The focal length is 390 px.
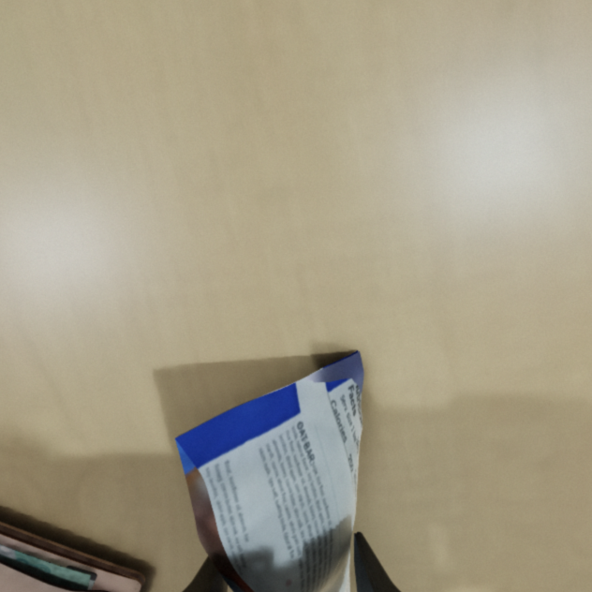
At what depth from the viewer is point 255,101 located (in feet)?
0.409

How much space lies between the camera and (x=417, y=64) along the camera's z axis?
120 millimetres

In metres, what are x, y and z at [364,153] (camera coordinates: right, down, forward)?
(0.023, -0.048, 0.128)

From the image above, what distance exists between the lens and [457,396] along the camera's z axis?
0.501 ft

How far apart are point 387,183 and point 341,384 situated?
7.3 centimetres

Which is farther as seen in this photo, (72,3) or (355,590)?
(355,590)

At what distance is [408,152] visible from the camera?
0.419 ft

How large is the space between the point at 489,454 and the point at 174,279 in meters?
0.143

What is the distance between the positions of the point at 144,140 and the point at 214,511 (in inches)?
4.63

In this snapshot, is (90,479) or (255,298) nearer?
(255,298)

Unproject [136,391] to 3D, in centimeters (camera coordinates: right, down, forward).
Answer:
(-6.4, 3.8, 15.7)

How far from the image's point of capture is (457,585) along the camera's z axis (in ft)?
0.589

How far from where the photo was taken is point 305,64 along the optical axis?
4.76 inches

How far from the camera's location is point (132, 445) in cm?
16.4

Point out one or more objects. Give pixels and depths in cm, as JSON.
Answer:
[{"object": "blue white packet", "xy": [242, 473], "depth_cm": 11.4}]

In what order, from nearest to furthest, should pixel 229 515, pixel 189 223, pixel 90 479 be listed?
pixel 229 515, pixel 189 223, pixel 90 479

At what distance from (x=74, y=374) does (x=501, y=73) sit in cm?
18.8

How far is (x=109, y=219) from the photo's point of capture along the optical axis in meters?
0.137
